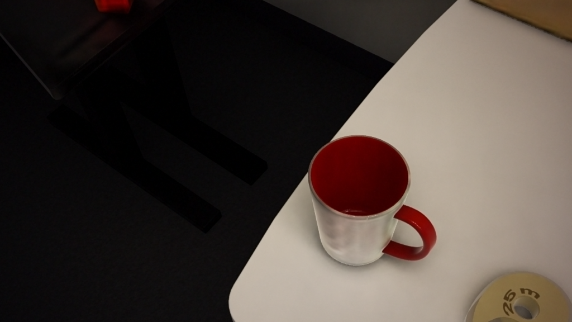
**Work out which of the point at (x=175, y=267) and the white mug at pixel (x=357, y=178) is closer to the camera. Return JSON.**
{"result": "white mug at pixel (x=357, y=178)"}

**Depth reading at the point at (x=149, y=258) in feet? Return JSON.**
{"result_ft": 4.7}

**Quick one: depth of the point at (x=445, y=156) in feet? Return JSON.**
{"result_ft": 2.3}

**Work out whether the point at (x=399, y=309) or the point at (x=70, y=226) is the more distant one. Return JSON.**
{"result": "point at (x=70, y=226)"}

